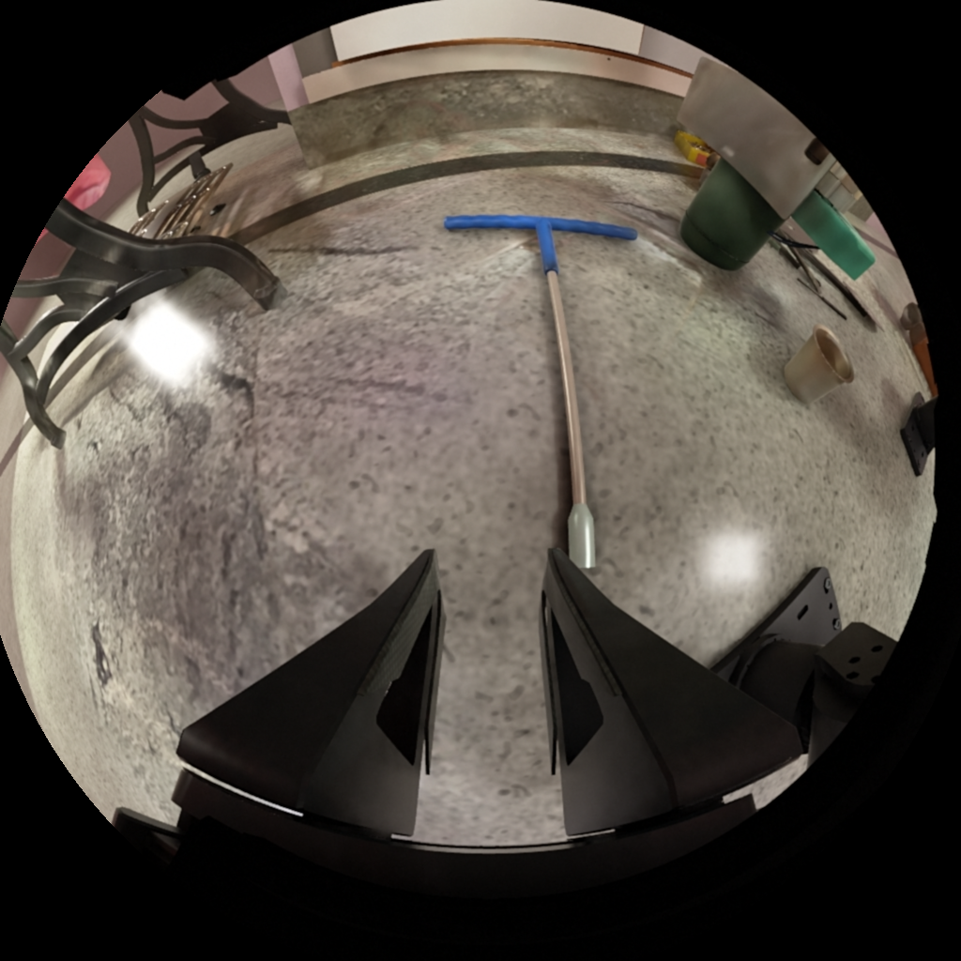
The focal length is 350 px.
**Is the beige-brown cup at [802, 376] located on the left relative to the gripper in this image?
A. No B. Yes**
A. No

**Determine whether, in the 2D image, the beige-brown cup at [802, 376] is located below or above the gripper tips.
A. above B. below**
A. above

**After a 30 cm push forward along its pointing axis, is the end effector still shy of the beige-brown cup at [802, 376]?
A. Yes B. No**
B. No

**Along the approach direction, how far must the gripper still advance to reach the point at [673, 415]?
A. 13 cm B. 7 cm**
A. 13 cm

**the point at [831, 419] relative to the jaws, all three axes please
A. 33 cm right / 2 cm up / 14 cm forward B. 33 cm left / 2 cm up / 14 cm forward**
A. 33 cm right / 2 cm up / 14 cm forward

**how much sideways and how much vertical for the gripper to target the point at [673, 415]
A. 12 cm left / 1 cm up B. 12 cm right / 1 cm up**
B. 12 cm right / 1 cm up

